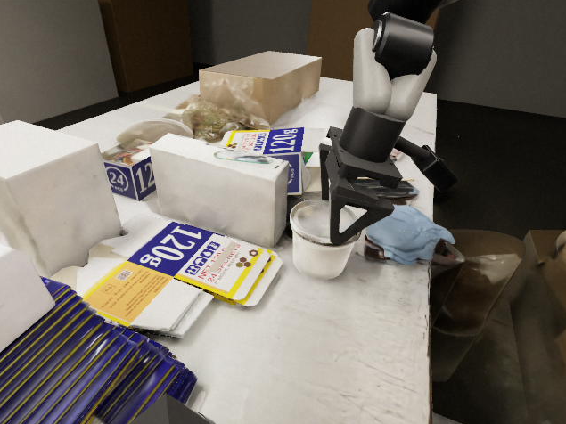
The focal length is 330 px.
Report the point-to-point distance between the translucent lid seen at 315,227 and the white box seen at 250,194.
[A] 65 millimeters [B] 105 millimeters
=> [B] 105 millimeters
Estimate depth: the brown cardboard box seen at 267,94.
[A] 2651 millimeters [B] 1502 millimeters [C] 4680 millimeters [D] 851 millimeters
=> [D] 851 millimeters
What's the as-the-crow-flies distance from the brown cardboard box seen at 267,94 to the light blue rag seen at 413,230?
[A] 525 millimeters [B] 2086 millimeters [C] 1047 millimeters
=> [A] 525 millimeters
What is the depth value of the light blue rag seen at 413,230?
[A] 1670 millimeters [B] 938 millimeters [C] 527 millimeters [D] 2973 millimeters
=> [C] 527 millimeters
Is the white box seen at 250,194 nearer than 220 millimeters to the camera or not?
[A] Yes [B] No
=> [B] No
